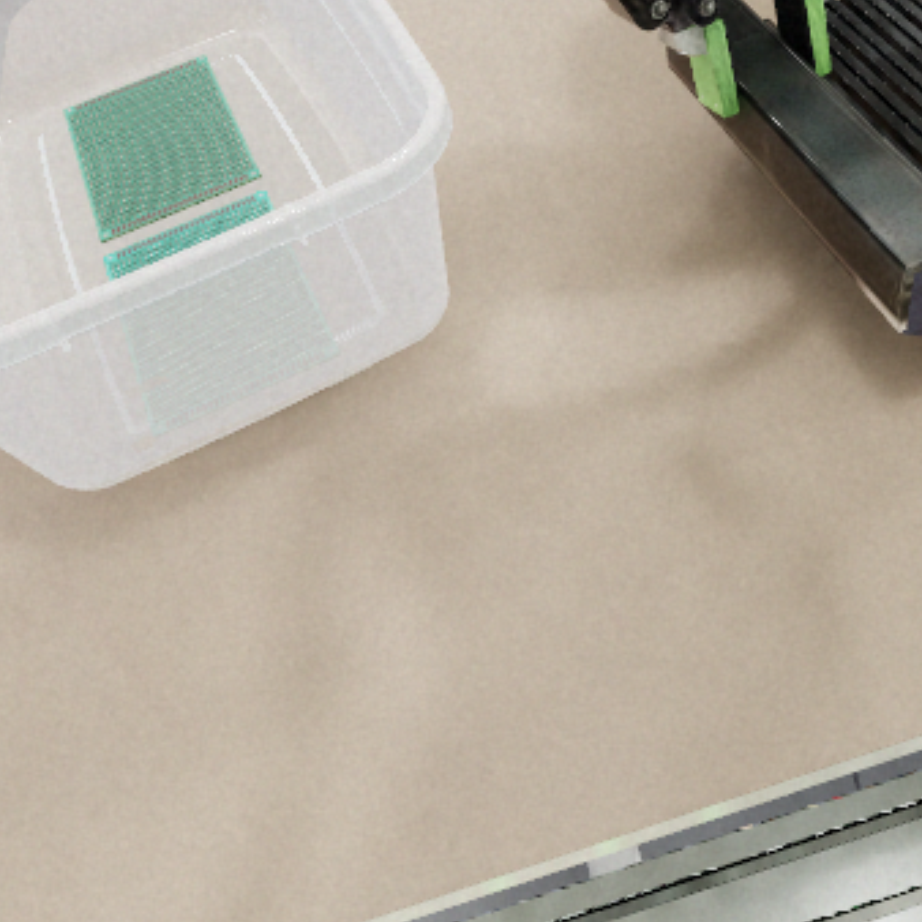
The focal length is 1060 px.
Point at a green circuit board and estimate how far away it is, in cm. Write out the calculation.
Pixel: (132, 156)
Endpoints: (82, 177), (232, 114)
Span in the image = sqrt((232 - 82)^2 + (177 - 114)^2) = 163 px
Physical span ≈ 8.0 cm
Depth = focal length * physical span / span in the image = 1060 * 8.0 / 163 = 52.0 cm
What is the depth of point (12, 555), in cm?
40.3
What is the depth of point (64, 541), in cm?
40.3
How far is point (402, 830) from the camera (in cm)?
32.1
